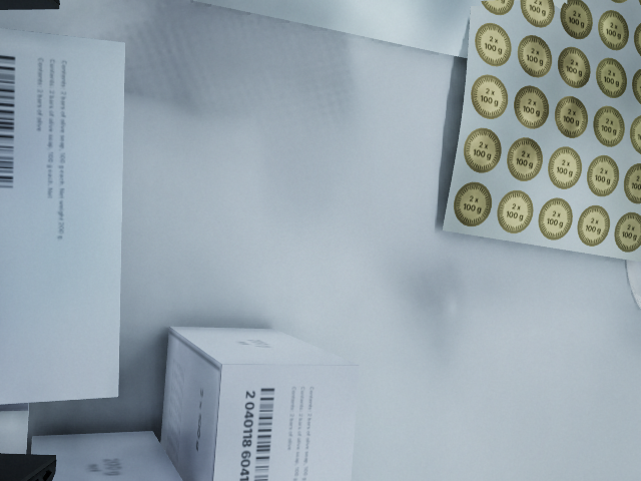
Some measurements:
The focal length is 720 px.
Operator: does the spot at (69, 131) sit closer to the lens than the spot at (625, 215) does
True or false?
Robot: true
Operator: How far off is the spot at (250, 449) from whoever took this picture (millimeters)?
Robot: approx. 222 millimeters
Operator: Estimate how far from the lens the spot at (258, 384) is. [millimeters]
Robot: approx. 223 millimeters
